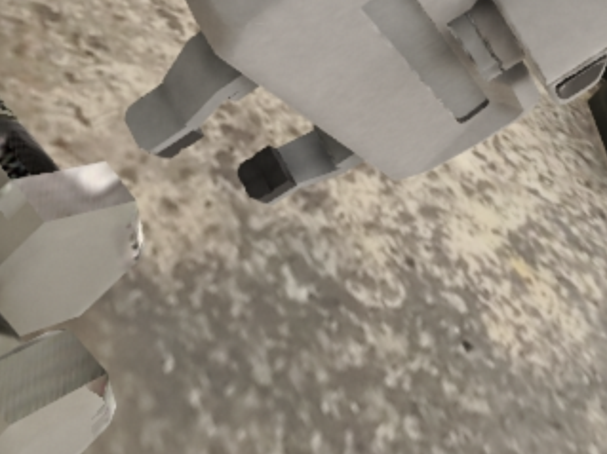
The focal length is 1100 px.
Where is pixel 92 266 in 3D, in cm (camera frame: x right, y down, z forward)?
(-8.1, 1.5, 43.0)

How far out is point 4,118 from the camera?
0.44 m

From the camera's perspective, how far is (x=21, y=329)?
1.425ft

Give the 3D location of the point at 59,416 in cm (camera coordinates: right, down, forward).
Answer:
(-7.6, 6.0, 35.3)

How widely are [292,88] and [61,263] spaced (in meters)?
0.12

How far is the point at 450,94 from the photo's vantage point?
42.4cm

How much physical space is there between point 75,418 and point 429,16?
173mm

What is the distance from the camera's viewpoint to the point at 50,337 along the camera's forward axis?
1.204 ft

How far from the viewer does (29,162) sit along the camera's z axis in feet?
1.41

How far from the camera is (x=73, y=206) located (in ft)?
1.32

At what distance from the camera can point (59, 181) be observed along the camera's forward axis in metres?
0.41

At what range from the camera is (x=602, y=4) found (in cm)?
34.9
